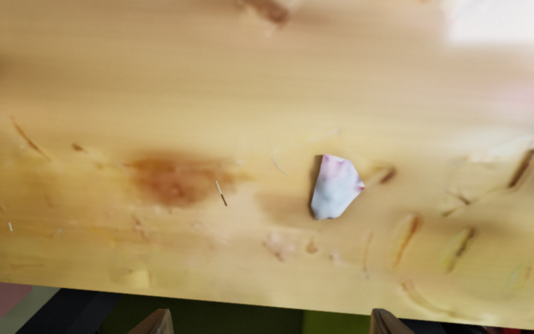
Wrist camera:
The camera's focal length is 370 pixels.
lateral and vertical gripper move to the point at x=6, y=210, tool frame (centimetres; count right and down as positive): -18.4, 5.2
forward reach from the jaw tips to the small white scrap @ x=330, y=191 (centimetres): 14.2
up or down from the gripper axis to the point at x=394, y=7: up
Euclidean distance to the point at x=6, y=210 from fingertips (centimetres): 24.8
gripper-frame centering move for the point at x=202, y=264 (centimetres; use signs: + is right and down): -4.8, 8.8
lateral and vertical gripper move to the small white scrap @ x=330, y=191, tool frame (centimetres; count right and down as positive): 3.8, 2.8
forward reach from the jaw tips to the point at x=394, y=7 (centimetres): 16.4
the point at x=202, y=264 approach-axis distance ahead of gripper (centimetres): 14.9
